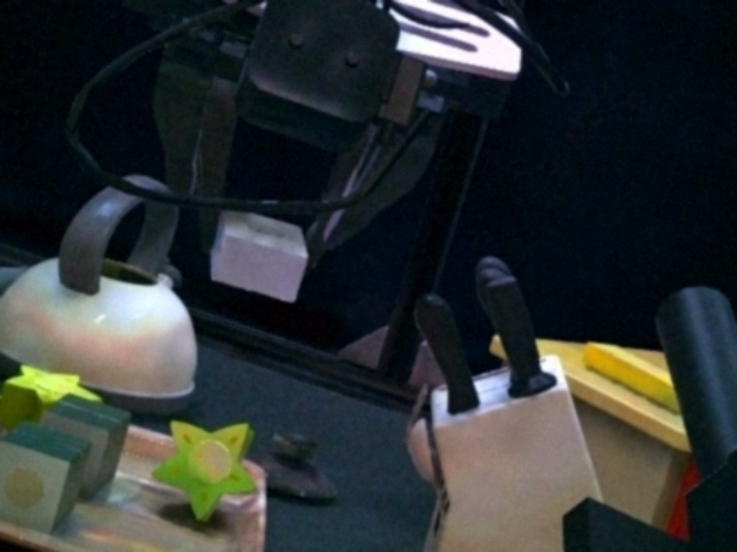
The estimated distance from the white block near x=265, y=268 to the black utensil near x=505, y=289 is 0.119 m.
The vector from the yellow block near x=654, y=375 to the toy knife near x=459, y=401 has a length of 0.188 m.
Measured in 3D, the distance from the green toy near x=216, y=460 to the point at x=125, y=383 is 0.176 m.
